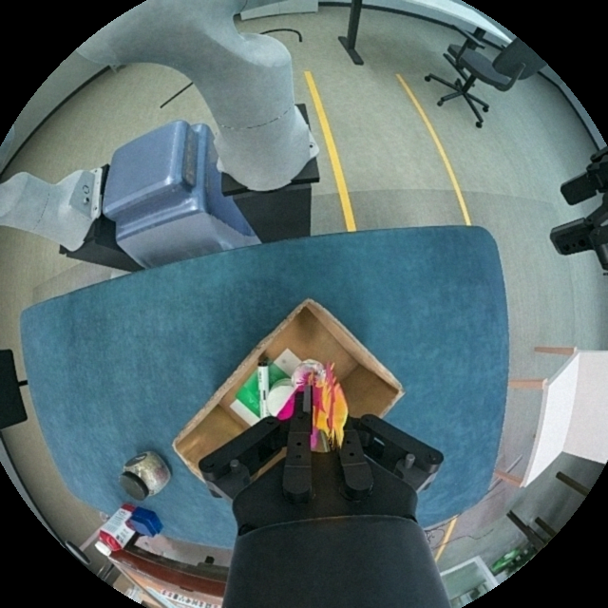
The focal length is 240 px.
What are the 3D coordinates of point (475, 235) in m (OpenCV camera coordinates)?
(0.336, -0.135, 0.364)

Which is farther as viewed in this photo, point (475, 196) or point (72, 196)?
point (475, 196)

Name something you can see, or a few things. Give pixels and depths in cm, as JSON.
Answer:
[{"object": "blue block", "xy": [143, 517], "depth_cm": 32.0}, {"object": "green tea packet", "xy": [250, 395], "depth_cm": 34.7}]

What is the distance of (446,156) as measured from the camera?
113.1 cm

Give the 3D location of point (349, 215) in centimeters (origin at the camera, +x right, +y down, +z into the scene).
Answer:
(22.9, -45.1, 112.6)

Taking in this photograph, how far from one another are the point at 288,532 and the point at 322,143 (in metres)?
1.483

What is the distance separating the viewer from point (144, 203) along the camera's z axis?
0.377m

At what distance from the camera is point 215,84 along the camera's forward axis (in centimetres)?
14.6

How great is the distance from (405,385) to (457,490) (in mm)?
356

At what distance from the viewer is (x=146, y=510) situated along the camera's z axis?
34.8 centimetres

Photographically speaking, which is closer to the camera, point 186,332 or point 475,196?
point 186,332

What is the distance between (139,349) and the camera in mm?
368

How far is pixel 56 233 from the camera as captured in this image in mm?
289

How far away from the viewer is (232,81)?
0.145 meters

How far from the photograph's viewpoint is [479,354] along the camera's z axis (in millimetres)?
356

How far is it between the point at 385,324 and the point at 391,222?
0.944m

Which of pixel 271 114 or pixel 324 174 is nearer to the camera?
pixel 271 114

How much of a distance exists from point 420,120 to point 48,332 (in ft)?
7.132
